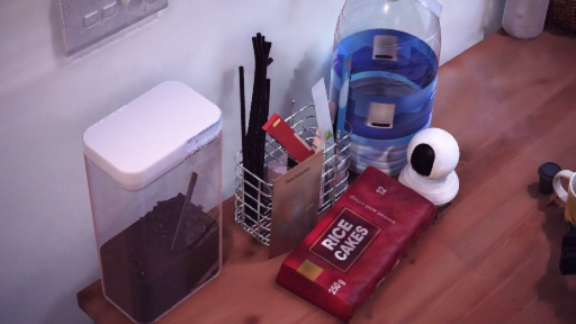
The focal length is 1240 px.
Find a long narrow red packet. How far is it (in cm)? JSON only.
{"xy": [294, 145], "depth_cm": 167.0}
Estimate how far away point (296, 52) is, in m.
1.758
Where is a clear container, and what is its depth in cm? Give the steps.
Position in the image: (169, 230)
Edges: (95, 239), (221, 221)
Span in pixels = √((221 − 95)² + (239 − 221)²) = 127 px
Physical span ≈ 16.6 cm
Depth = focal length × physical span / span in pixels = 1240 × 16.6 / 127 = 162.1 cm
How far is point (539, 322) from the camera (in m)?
1.661
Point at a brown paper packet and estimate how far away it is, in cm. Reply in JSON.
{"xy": [290, 198], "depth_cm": 167.0}
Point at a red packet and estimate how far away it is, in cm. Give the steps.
Position in the image: (315, 267)
Edges: (324, 217), (389, 272)
Span in pixels = √((389 − 324)² + (272 − 217)²) = 85 px
Physical span ≈ 11.9 cm
Depth = focal length × physical span / span in pixels = 1240 × 11.9 / 85 = 173.6 cm
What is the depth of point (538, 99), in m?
1.985
